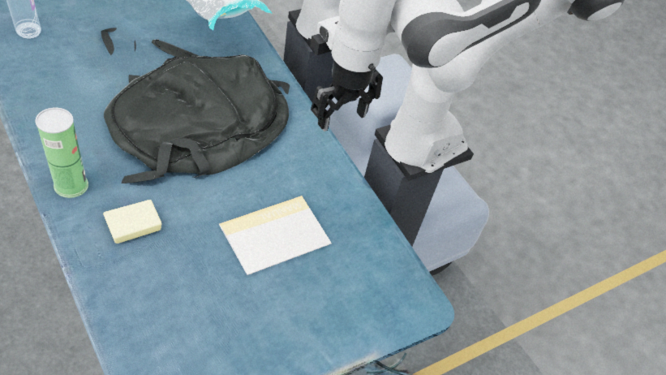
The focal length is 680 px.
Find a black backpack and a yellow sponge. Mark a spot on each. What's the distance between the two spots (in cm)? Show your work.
Black backpack: pixel (199, 128), depth ≈ 164.1 cm
Yellow sponge: pixel (145, 216), depth ≈ 147.8 cm
Difference in the image plane ≈ 22.9 cm
Depth difference = 164.1 − 147.8 = 16.3 cm
Distance = √(difference in the image plane² + depth difference²) = √(22.9² + 16.3²) = 28.1 cm
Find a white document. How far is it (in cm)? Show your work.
Location: (273, 234)
Edges: (232, 249), (316, 218)
Size in pixels = √((316 − 232)² + (249 − 218)²) = 90 px
Physical size ≈ 21.0 cm
Depth = focal length × physical size / size in pixels = 680 × 21.0 / 90 = 158.7 cm
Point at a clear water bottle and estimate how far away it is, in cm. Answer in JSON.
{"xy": [27, 21], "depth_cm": 170.7}
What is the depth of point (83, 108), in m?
1.654
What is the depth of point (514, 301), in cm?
251.5
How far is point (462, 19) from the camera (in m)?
1.106
